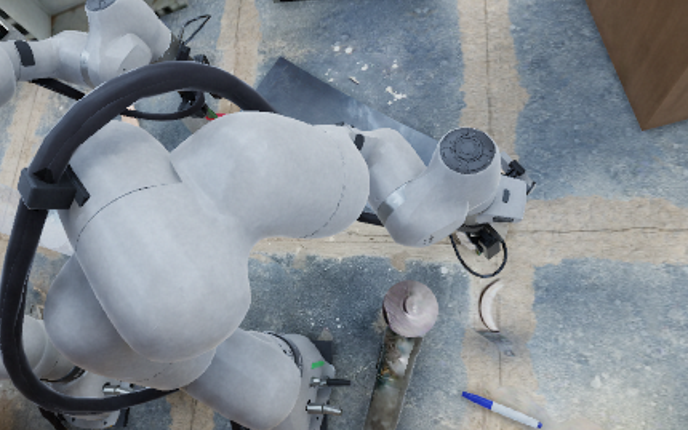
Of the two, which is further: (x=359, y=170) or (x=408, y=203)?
(x=408, y=203)

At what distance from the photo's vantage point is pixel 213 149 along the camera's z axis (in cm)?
39.3

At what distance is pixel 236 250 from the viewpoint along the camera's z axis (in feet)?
1.244

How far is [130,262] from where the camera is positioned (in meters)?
0.338

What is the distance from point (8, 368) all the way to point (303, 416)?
0.540m

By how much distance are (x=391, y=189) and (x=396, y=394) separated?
0.409 m

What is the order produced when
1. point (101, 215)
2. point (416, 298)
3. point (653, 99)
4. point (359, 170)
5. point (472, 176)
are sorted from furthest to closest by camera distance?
point (653, 99) > point (416, 298) > point (472, 176) > point (359, 170) > point (101, 215)

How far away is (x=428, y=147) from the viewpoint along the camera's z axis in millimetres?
1076

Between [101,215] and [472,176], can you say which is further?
[472,176]

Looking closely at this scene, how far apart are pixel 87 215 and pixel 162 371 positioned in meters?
0.195

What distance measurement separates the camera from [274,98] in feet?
3.909

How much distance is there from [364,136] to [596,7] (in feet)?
2.427

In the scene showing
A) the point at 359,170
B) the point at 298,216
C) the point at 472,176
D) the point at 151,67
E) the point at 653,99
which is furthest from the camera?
the point at 653,99

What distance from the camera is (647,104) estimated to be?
95.4 cm

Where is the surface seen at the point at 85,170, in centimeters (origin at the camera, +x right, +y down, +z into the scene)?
(-19.8, -3.4, 38.0)

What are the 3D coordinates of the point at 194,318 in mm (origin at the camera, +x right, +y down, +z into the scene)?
(-103, 72, 336)

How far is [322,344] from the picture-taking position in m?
0.979

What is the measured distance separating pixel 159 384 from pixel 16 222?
22.4 centimetres

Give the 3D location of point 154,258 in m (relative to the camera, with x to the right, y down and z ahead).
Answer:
(-0.131, 0.030, 0.338)

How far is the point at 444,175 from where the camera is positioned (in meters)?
0.631

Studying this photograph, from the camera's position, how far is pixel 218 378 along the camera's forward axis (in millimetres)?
611

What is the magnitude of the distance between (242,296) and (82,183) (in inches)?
5.88
